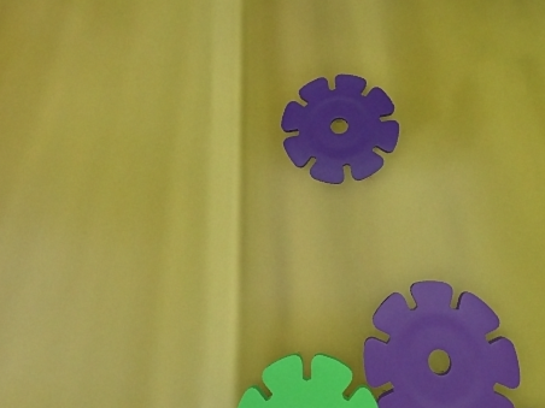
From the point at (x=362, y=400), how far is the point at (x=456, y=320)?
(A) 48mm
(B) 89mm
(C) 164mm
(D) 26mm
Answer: D
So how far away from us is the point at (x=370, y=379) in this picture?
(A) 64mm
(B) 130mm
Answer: A
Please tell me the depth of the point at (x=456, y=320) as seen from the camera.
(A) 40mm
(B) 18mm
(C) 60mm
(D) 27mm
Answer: C
